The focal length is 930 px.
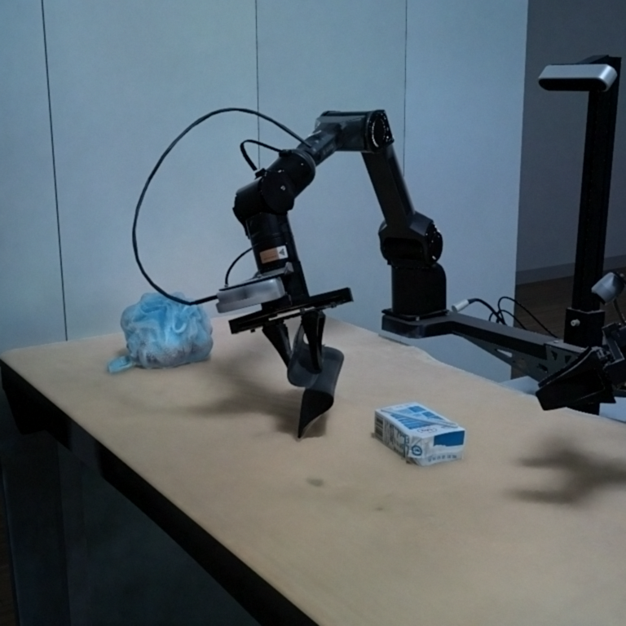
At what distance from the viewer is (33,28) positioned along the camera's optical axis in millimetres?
1519

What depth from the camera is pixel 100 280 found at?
1672 millimetres

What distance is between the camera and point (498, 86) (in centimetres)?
223.2

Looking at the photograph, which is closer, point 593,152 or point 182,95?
point 593,152

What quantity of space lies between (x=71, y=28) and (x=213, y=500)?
91.7cm

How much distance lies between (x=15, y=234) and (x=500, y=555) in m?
1.02

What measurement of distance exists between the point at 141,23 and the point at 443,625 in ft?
3.97

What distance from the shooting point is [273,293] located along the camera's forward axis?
3.720ft

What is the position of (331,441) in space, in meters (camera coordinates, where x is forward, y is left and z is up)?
(1.181, -0.023, -0.162)

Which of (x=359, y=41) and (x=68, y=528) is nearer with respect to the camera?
(x=68, y=528)

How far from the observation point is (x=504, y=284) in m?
2.38

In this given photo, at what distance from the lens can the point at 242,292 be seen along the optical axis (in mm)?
1137

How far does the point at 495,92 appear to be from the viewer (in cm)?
223.0

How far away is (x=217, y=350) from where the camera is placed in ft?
5.19

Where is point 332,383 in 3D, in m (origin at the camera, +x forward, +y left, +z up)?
(1.192, -0.026, -0.090)

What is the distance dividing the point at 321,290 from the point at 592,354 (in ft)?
3.64
